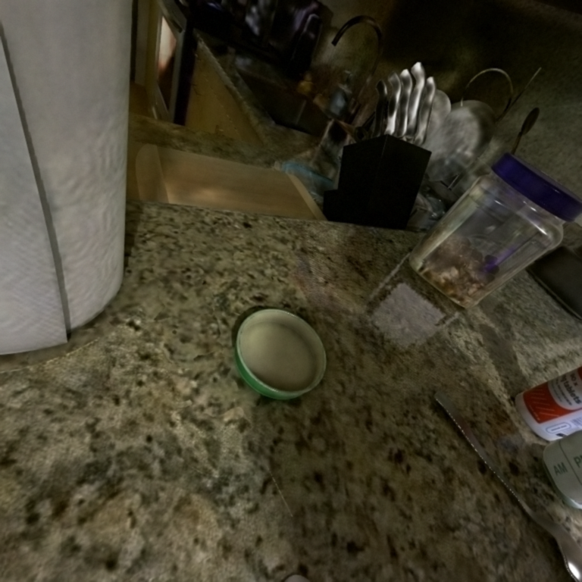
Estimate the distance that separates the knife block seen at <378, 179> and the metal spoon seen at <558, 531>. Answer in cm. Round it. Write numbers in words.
fifty centimetres
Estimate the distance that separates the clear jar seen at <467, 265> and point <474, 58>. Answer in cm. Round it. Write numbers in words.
ninety-seven centimetres
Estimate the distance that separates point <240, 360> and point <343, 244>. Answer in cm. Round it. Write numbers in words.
twenty-five centimetres
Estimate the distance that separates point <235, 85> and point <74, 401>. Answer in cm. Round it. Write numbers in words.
one hundred twenty-one centimetres
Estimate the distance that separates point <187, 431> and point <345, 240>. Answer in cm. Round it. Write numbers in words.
thirty-one centimetres
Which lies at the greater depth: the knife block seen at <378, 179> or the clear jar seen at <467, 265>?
the knife block
